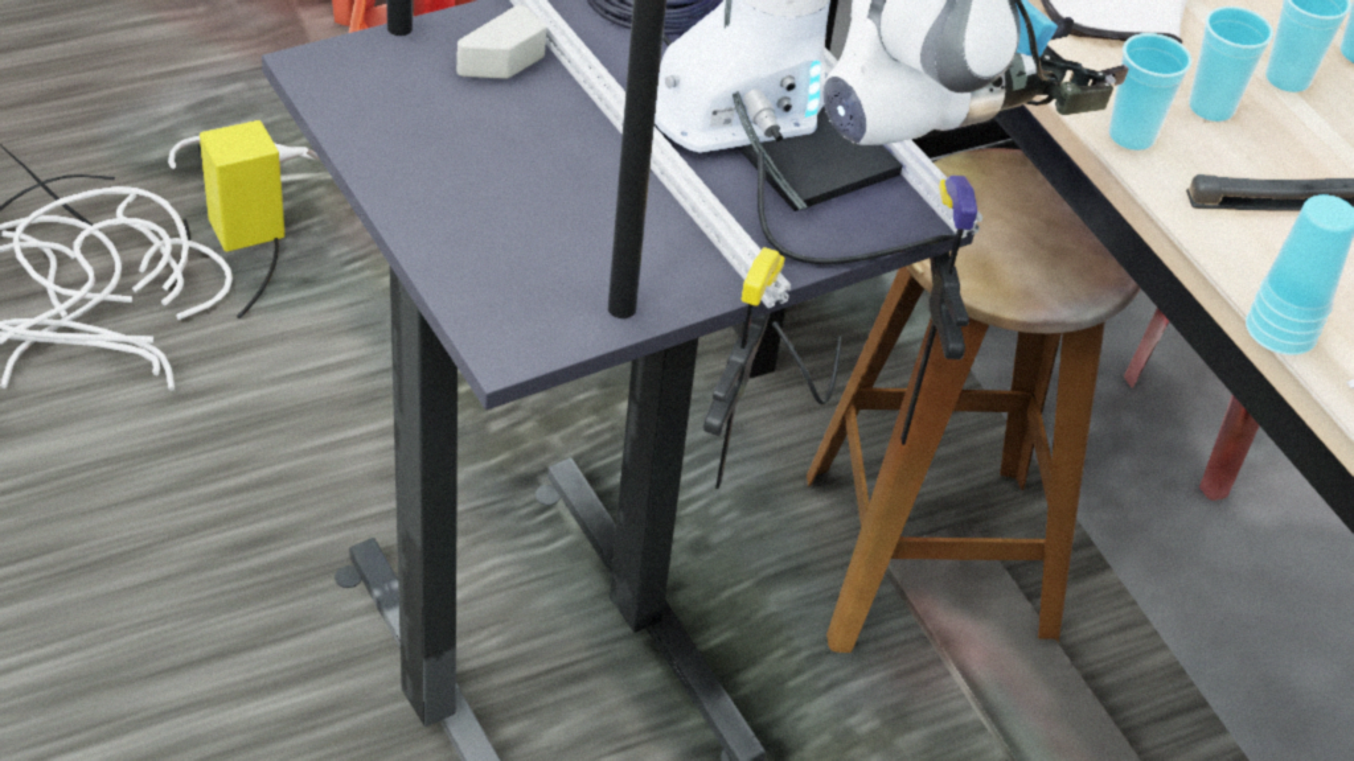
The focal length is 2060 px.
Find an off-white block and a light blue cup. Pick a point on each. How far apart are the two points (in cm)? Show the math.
Off-white block: at (520, 32), depth ≈ 236.9 cm
Light blue cup: at (1165, 64), depth ≈ 228.4 cm
Offset in the image plane ≈ 72.3 cm
Depth offset = 236.9 - 228.4 = 8.5 cm
Distance = √(offset in the image plane² + depth offset²) = √(72.3² + 8.5²) = 72.8 cm
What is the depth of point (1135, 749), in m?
2.99
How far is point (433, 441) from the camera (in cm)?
243.7
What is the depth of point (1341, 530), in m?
3.31
